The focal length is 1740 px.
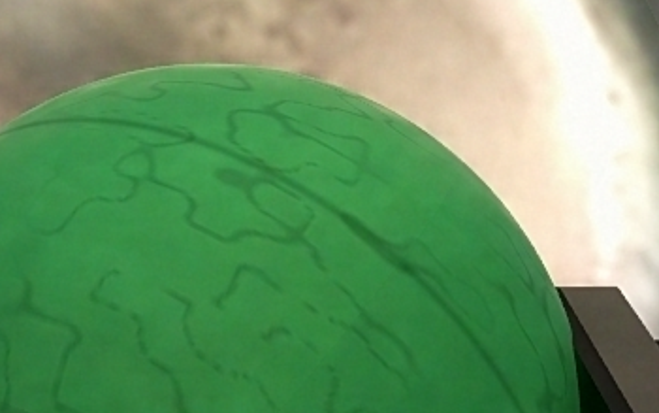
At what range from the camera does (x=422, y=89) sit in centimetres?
19.0

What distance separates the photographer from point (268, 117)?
0.131 m

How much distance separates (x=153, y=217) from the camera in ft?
0.401

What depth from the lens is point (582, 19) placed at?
0.618 feet

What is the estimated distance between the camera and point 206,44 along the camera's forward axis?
0.613 ft

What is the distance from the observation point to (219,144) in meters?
0.127

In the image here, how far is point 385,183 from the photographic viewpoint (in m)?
0.129

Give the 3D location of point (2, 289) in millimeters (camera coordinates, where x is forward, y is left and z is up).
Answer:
(122, 23, -6)

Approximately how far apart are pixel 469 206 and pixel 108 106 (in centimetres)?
2.9

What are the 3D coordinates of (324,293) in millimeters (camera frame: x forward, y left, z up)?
(121, 0, -6)

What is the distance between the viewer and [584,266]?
19.4cm

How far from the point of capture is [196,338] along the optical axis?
0.118 meters

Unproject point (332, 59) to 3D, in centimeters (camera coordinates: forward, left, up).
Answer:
(18.8, 0.0, 1.6)
